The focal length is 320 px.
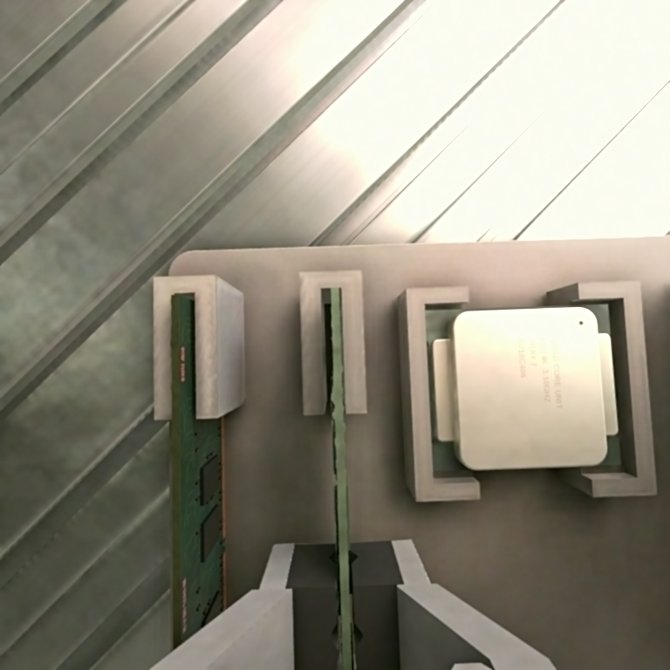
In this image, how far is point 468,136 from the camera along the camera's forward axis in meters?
0.114

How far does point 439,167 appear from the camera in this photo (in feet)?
0.373

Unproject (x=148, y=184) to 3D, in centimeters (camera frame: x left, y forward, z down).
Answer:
(6.5, 11.3, -5.3)

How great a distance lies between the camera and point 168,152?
11.4 cm

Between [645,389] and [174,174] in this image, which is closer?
[645,389]

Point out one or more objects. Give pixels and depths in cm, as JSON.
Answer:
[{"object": "silver cpu", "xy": [521, 363], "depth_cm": 8.7}, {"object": "green ram stick", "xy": [341, 559], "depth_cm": 6.1}]

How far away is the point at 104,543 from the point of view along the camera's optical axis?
0.351ft

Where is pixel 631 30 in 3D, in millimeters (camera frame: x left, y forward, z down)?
(-106, 116, -109)

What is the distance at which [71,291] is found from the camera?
0.365 ft

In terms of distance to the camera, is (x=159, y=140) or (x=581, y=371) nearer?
(x=581, y=371)

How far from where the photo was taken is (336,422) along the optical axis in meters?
0.063

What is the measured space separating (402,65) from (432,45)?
0.013 metres

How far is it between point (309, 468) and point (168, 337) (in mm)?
57

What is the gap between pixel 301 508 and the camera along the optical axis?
0.100 meters

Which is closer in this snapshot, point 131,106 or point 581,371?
point 581,371

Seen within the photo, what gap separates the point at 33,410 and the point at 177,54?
13.4 centimetres

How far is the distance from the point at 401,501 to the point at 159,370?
80mm

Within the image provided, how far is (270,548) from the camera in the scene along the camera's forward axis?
10.0cm
